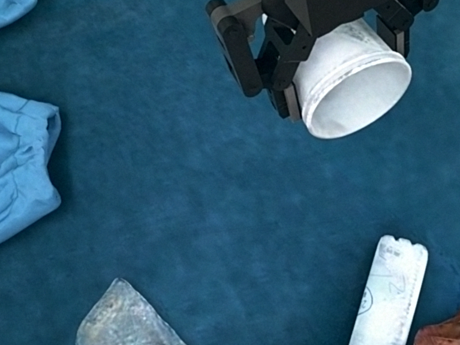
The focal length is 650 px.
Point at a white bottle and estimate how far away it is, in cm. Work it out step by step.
Pixel: (387, 341)
Edge pixels: (356, 317), (408, 332)
Size in the image = √((408 - 356)² + (332 - 317)²) = 54 px
Physical size ≈ 4.3 cm
Depth = focal length × physical size / size in the image = 650 × 4.3 / 54 = 51.8 cm
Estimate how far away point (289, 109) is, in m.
0.409
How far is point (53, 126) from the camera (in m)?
0.598
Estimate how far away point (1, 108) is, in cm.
58.6
